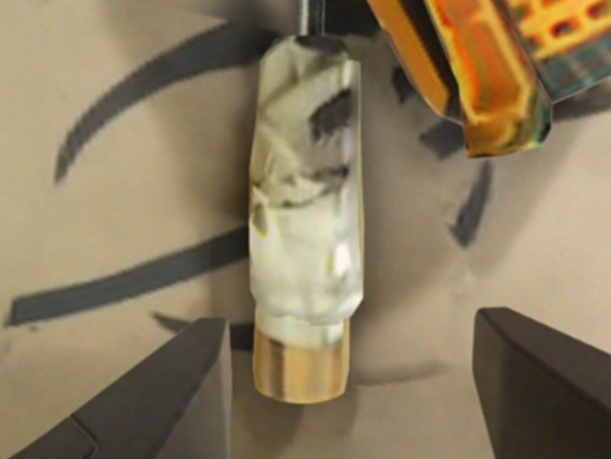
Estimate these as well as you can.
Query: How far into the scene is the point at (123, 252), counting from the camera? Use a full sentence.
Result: The point at (123, 252) is at a depth of 22.6 centimeters.
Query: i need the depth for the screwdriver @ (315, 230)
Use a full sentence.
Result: The camera is separated from the screwdriver @ (315, 230) by 19.5 centimeters.
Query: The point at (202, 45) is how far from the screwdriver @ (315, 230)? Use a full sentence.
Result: The real-world distance between the screwdriver @ (315, 230) and the point at (202, 45) is approximately 6.1 centimeters.
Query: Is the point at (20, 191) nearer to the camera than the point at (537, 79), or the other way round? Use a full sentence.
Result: In the comparison between the point at (537, 79) and the point at (20, 191), the closer to the camera is the point at (537, 79).
